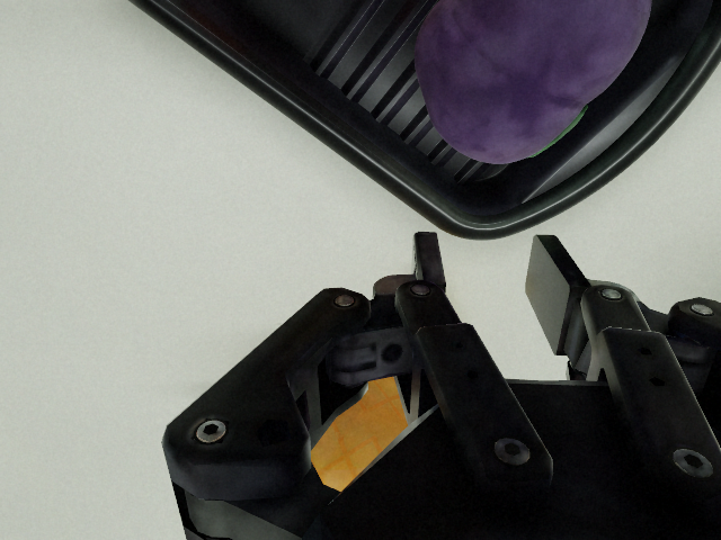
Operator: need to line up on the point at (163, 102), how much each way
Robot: Translate 137 millimeters to the left and 32 millimeters up.
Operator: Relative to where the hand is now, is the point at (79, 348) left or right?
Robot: My answer: left.
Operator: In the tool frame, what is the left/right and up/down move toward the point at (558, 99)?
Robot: The sideways and vertical offset from the gripper's axis to the point at (558, 99) is 27 millimeters to the right and 46 millimeters up.
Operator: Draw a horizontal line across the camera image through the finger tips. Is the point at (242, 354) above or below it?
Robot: In the camera image, the point at (242, 354) is below the finger tips.
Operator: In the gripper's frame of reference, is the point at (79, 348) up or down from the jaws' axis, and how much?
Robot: The up/down offset of the point at (79, 348) from the tool axis, in the gripper's frame, is 130 millimeters down.
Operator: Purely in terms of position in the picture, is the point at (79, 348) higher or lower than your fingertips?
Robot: The point at (79, 348) is lower in the picture.
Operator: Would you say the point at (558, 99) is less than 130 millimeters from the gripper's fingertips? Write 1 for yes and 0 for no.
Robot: 1
